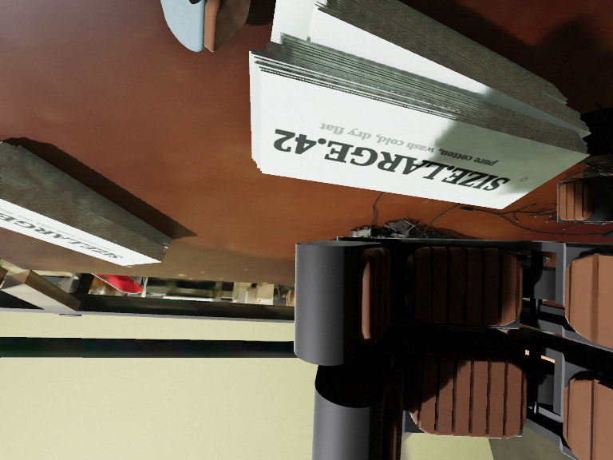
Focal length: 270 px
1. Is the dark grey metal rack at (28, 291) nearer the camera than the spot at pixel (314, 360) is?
no
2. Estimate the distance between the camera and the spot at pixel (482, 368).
59 millimeters
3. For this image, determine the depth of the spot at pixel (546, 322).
63 millimeters
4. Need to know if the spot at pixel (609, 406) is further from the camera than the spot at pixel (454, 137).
no
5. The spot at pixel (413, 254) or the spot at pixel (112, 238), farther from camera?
the spot at pixel (112, 238)
